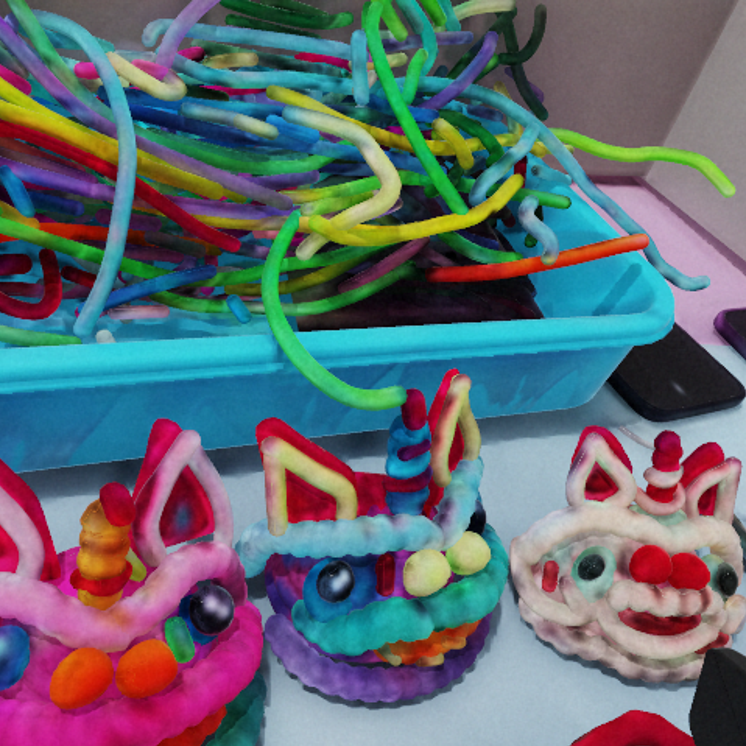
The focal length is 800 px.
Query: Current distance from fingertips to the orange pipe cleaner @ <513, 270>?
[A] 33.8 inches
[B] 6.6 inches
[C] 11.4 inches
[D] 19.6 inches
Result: C
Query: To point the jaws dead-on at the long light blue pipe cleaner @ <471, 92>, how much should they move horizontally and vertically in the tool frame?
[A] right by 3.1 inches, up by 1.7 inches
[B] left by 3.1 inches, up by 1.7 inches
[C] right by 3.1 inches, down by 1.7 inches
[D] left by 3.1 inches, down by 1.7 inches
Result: A
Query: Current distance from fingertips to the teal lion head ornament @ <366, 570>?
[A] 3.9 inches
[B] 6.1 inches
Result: B
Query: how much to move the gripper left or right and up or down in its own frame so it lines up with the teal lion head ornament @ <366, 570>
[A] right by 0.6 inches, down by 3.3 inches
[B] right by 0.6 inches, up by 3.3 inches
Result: A
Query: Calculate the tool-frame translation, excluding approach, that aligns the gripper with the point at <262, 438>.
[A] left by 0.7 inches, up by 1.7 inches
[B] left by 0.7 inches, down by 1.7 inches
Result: B
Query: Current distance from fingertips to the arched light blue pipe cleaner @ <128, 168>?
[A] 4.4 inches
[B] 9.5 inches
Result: B
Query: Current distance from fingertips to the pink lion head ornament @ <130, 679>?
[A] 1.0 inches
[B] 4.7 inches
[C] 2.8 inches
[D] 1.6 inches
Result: B
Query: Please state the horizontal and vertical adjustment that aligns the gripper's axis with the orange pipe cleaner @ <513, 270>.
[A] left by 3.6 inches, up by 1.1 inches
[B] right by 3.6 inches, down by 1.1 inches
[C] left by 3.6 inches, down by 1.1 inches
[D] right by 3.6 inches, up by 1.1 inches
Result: B
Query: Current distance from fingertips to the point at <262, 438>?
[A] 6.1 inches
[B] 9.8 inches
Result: A
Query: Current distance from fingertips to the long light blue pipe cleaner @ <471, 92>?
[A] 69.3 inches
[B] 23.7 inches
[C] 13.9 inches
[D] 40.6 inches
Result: C
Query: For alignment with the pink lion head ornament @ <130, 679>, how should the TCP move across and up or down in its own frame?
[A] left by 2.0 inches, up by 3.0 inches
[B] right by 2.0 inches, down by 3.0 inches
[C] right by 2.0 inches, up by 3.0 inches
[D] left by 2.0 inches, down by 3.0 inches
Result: D
